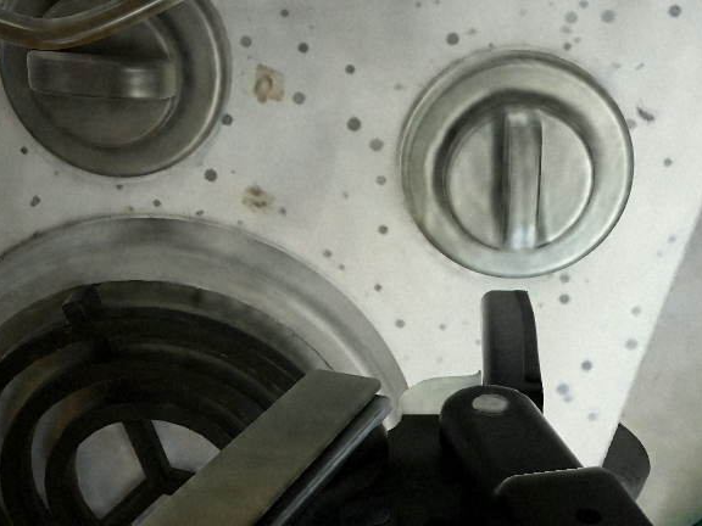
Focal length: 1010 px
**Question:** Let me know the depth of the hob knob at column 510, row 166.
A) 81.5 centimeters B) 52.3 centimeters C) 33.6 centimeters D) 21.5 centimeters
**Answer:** D

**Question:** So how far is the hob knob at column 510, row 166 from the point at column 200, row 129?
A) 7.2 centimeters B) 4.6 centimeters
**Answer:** A

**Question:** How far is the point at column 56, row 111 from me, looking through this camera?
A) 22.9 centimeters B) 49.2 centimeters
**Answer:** A

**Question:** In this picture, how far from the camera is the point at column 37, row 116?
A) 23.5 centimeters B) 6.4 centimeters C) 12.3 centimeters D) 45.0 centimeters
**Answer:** A

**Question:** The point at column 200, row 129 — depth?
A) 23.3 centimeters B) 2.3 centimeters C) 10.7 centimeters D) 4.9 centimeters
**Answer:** A

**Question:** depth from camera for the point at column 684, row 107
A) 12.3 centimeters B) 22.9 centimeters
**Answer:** B

